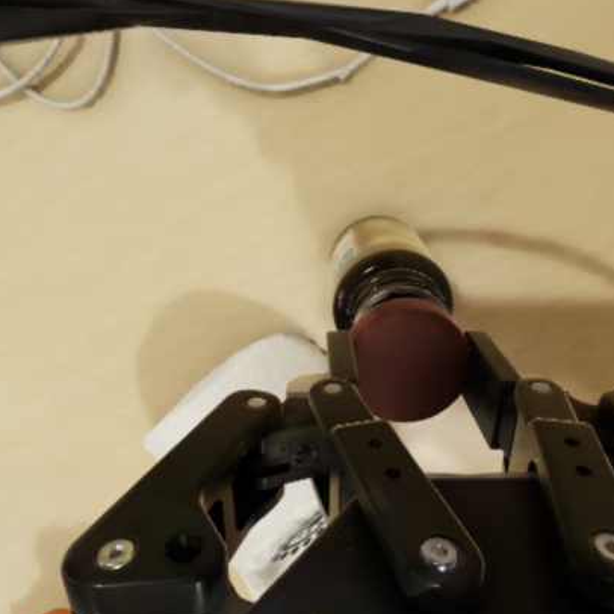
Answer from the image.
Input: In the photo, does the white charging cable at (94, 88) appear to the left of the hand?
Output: yes
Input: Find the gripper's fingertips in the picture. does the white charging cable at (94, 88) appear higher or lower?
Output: higher
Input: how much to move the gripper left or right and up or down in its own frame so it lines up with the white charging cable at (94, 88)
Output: left 122 millimeters; up 87 millimeters
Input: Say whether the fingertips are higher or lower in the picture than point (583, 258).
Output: lower
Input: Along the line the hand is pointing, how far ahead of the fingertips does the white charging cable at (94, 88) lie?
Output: 89 millimeters
